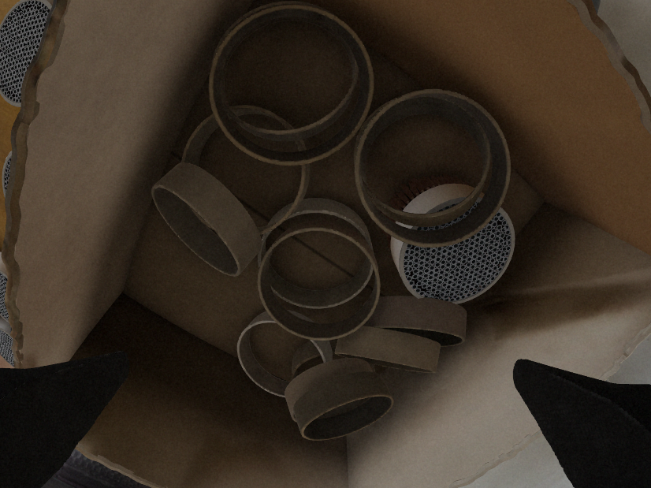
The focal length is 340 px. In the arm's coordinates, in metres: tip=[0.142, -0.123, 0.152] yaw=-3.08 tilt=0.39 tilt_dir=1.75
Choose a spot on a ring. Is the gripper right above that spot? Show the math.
Ring: at (243, 352)
Going straight down, the gripper lands at: (321, 161)
Gap right in the image ≈ -0.083 m
Gap up in the image ≈ -0.183 m
Image right, in the arm's axes = (cos(yaw), sin(yaw)) = (cos(-3.08), sin(-3.08)) = (-0.998, -0.062)
Image up, in the arm's axes = (-sin(yaw), cos(yaw)) = (0.062, -0.998)
Move = gap right · image right + gap up · image up = -0.083 · (-0.998, -0.062) + (-0.183) · (0.062, -0.998) = (0.071, 0.188) m
Target = tip + move = (0.142, -0.123) + (0.071, 0.188) = (0.213, 0.065) m
Distance to move = √(0.071² + 0.188²) = 0.201 m
Lined up (within 0.02 m)? 0.201 ≥ 0.02, so no
